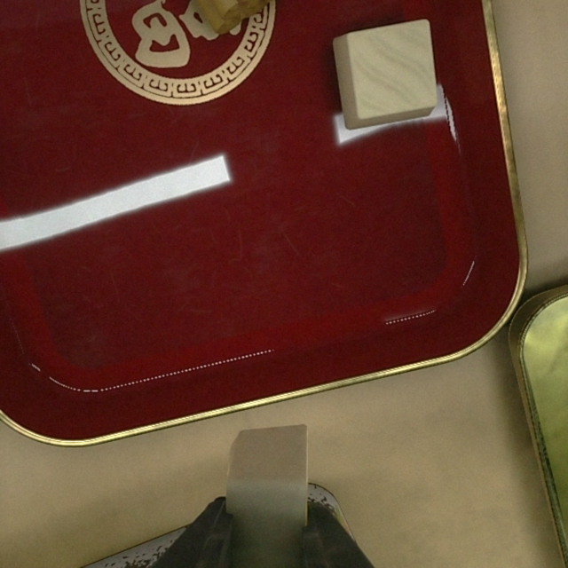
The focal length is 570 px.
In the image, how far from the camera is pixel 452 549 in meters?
0.209

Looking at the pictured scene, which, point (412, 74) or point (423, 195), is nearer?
point (412, 74)

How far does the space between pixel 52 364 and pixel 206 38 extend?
0.113m

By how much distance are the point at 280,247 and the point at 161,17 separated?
0.076 m

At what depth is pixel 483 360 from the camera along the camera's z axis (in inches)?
7.62

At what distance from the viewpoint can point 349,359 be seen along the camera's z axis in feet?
0.580

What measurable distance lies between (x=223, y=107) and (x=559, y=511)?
184 millimetres

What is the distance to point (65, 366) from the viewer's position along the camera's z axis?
186mm

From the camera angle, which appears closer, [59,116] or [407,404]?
[59,116]

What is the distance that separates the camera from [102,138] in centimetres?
17.1

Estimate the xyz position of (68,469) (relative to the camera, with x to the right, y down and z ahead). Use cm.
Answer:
(-7.5, 6.5, 19.8)

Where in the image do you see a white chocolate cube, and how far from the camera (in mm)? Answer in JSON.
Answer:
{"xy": [378, 92], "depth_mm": 155}

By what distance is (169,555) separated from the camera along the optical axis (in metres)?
0.081

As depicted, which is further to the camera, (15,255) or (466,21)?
(15,255)

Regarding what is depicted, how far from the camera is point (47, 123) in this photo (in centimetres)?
17.0

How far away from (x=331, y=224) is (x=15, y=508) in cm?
15.0

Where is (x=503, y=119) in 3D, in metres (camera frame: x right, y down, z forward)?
(0.060, -0.045, 0.155)

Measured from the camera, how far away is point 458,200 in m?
0.178
